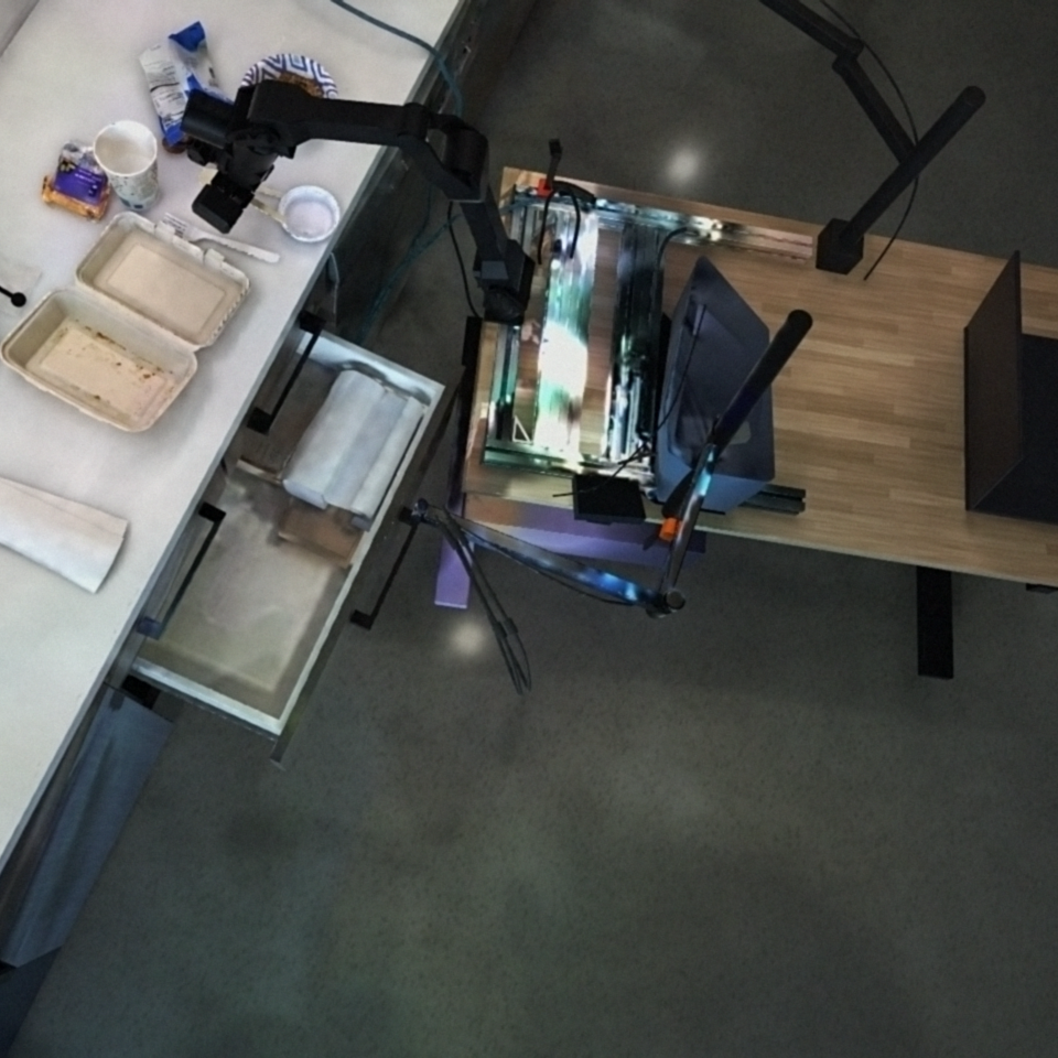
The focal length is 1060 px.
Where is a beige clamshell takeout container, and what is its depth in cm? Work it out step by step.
Position in the image: (118, 328)
Endpoints: (75, 278), (193, 373)
Size in pixels = sqrt((193 - 75)^2 + (373 - 278)^2) = 151 px
Actual size: about 22.4 cm
Distance = focal length * actual size / size in pixels = 1060 * 22.4 / 151 = 157.2 cm
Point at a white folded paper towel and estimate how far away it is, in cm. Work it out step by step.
Position in the image: (55, 524)
Endpoints: (18, 551), (49, 493)
Size in pixels = sqrt((49 - 18)^2 + (551 - 493)^2) = 66 px
Actual size: about 9.0 cm
Distance = focal length * actual size / size in pixels = 1060 * 9.0 / 66 = 144.5 cm
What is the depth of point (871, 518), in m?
1.76
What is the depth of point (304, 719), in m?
1.77
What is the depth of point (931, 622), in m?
2.42
